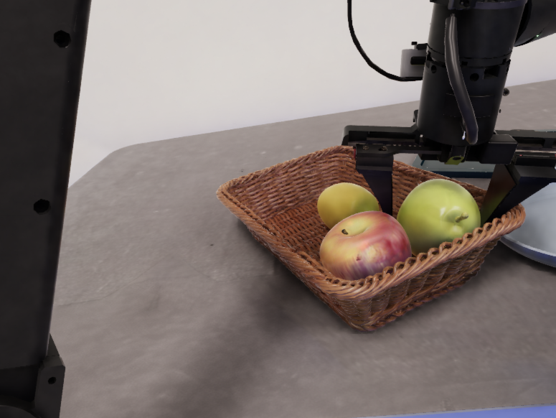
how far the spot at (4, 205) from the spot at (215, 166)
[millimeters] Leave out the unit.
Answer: 676
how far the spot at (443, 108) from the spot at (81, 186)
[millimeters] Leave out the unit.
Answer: 719
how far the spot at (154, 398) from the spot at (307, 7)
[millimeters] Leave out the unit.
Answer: 804
